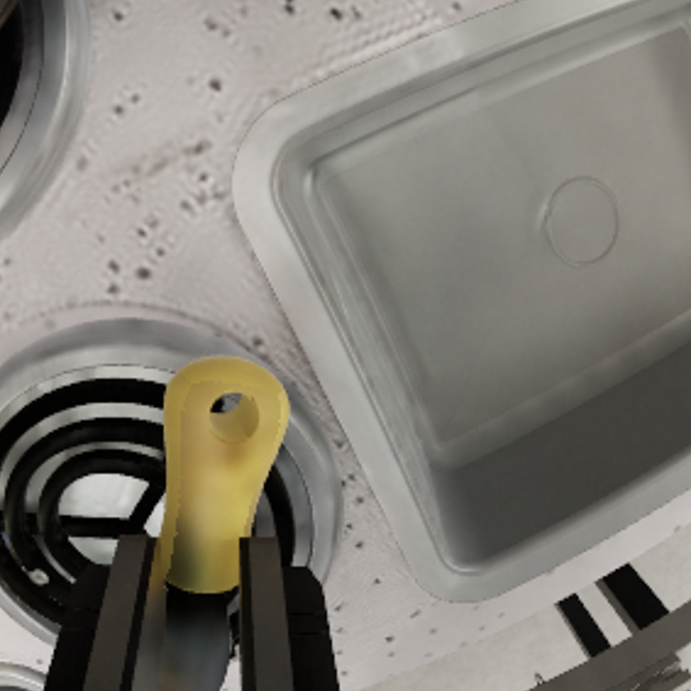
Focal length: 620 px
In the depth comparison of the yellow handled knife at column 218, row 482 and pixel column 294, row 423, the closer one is the yellow handled knife at column 218, row 482.
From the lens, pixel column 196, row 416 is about 0.095 meters away.
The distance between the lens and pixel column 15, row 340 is 0.170 meters.
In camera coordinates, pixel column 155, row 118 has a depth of 0.160 meters.
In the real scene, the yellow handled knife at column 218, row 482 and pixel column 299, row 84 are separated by 0.116 meters, point to point.
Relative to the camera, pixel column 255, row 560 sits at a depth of 0.095 meters.
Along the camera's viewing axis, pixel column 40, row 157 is 0.148 meters out.
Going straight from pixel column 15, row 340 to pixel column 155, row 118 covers 0.080 meters.
